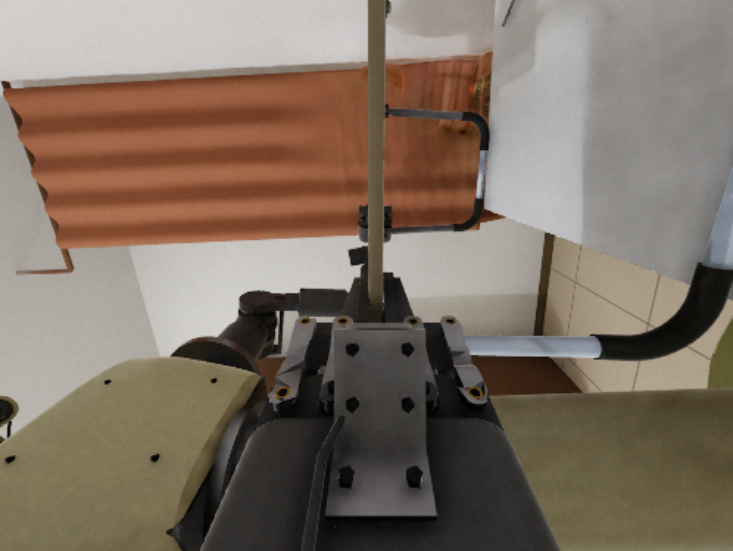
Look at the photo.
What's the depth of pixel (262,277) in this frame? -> Pixel (262,277) has a depth from the camera of 190.3 centimeters.
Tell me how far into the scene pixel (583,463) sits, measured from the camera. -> The camera is separated from pixel (583,463) by 30.3 centimeters.
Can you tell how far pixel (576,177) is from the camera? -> The distance from the camera to pixel (576,177) is 37.7 centimeters.
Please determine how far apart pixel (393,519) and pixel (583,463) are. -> Pixel (393,519) and pixel (583,463) are 33.4 centimeters apart.
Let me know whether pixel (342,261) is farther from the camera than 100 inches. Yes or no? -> No.
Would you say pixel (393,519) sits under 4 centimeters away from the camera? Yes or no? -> No.
